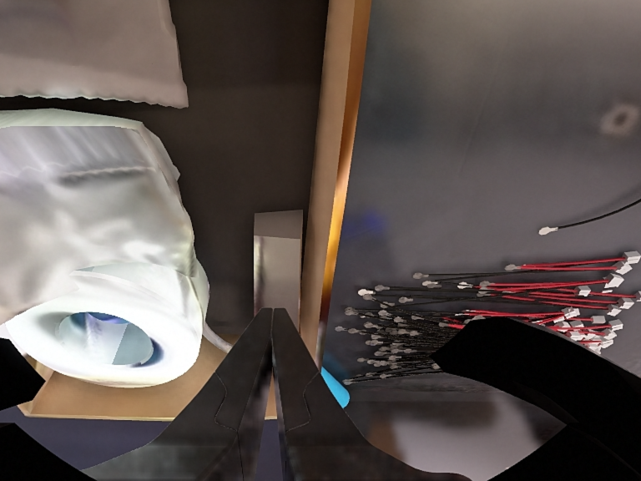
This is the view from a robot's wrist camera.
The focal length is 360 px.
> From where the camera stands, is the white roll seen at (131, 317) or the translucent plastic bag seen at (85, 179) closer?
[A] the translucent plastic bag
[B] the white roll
A
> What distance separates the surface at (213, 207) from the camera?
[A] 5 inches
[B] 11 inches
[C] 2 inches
A
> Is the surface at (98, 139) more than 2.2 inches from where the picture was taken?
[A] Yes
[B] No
A
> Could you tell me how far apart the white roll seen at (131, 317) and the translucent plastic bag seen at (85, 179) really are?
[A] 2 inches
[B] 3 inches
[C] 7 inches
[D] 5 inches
A
